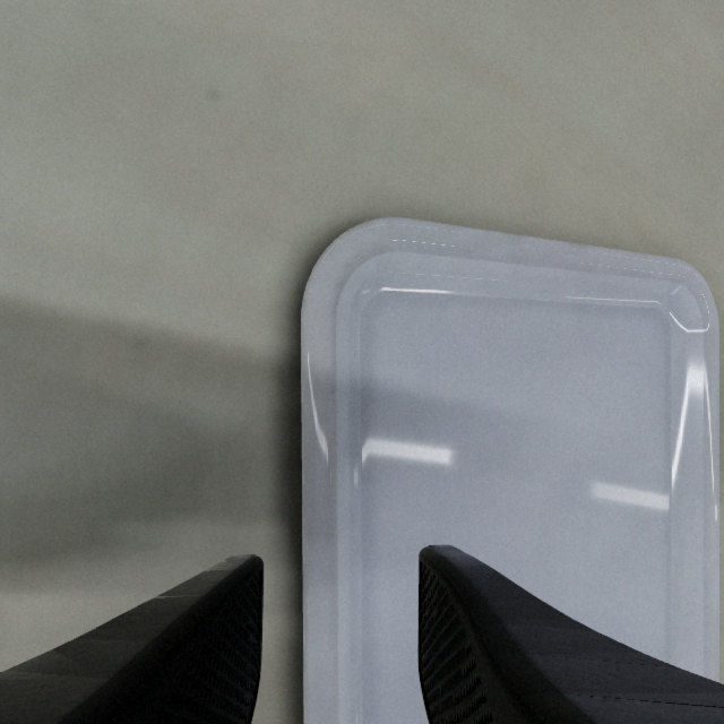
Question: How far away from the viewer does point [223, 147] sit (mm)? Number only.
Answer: 114

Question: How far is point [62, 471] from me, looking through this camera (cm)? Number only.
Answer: 10.0

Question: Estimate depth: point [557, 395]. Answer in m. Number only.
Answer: 0.162

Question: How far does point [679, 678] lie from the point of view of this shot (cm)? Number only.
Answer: 3.2

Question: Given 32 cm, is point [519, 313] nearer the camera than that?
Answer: Yes

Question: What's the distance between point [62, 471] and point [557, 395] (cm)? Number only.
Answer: 15.9

